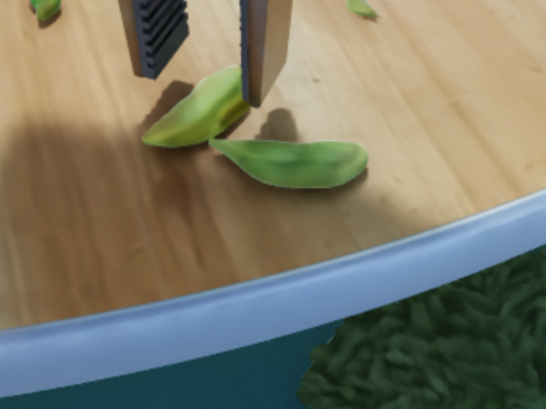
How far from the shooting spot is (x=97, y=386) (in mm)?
373

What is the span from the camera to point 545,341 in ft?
1.308

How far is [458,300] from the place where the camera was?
0.415m

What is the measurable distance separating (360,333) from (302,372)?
3.4cm

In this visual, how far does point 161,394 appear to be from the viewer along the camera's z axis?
37.8 cm

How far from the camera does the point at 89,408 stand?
364 mm

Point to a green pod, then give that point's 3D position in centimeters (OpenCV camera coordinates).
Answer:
(283, 164), at (0.3, -1.1, 23.3)

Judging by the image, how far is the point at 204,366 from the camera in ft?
1.294

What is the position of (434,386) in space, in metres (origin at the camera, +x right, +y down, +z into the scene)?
(0.075, 0.085, 0.378)

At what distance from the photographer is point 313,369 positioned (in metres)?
0.395

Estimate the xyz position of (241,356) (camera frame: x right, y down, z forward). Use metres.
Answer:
(-0.015, 0.074, 0.403)

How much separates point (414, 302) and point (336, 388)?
0.063 meters

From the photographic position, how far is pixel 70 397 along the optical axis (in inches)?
14.40
